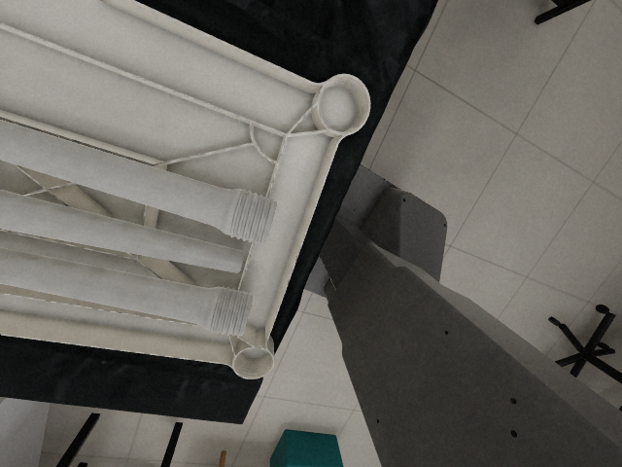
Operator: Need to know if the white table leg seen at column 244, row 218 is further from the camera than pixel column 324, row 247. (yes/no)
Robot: no
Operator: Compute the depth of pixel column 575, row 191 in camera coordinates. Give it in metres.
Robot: The photo places pixel column 575, row 191 at a depth of 1.322 metres.
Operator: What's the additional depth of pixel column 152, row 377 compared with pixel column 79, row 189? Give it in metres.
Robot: Pixel column 152, row 377 sits deeper in the scene than pixel column 79, row 189, by 0.100 metres.
